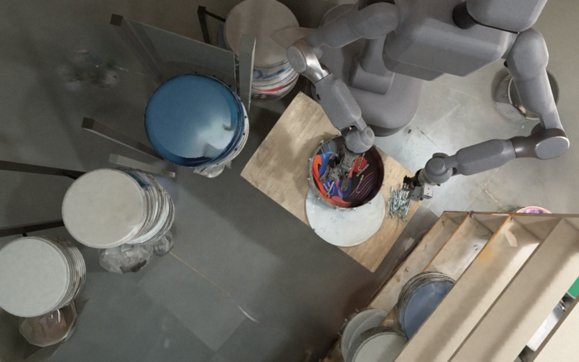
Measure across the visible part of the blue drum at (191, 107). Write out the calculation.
True span ≈ 36.7 cm
Edges: (184, 74), (206, 166)
Apparent span = √((206 - 184)² + (166 - 74)²) = 95 px
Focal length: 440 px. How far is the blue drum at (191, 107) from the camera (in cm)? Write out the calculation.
Depth = focal length · true span / apparent span = 440 · 36.7 / 95 = 170.0 cm
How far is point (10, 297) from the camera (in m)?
1.659
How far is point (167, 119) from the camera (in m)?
1.669
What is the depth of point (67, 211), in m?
1.640
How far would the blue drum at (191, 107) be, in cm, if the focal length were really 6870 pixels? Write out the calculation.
Depth = focal length · true span / apparent span = 6870 · 36.7 / 95 = 2654.0 cm
